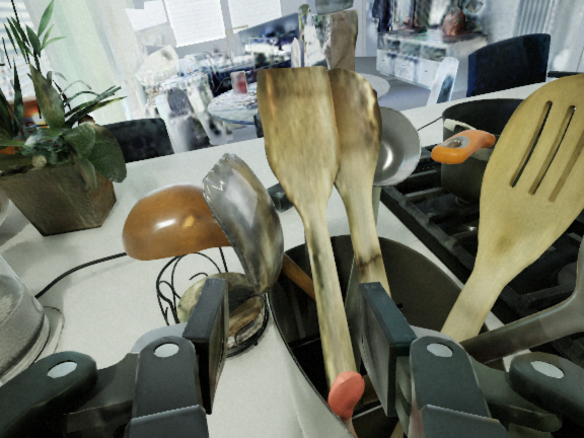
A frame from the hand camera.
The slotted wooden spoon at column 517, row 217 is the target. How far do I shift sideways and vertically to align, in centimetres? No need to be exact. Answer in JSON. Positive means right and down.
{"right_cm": 13, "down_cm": -1}
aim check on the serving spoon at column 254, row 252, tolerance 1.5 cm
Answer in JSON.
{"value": false}
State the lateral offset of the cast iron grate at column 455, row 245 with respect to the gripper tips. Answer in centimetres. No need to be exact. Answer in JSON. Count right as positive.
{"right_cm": 23}
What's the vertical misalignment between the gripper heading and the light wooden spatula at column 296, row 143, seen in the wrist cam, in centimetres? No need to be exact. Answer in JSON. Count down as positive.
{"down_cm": -5}
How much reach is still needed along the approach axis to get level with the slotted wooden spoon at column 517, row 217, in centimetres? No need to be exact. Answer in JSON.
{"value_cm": 8}
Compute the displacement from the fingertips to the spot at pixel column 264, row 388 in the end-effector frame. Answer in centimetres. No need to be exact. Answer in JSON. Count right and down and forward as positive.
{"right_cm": -2, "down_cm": 19, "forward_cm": 19}
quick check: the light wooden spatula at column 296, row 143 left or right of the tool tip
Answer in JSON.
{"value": "right"}
